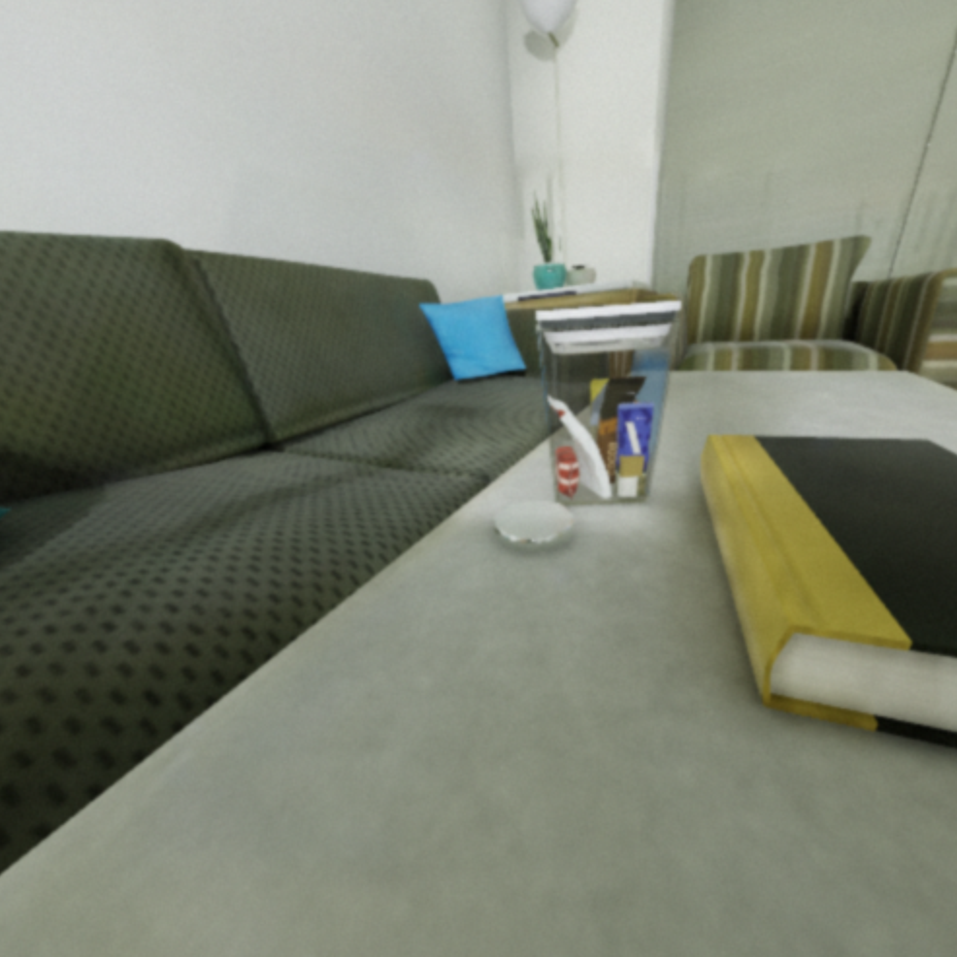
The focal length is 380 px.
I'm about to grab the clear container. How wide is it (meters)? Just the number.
0.092
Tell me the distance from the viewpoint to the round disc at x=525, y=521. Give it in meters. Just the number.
0.300
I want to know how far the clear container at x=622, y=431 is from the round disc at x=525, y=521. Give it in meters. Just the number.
0.106
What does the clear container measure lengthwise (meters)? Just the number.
0.150
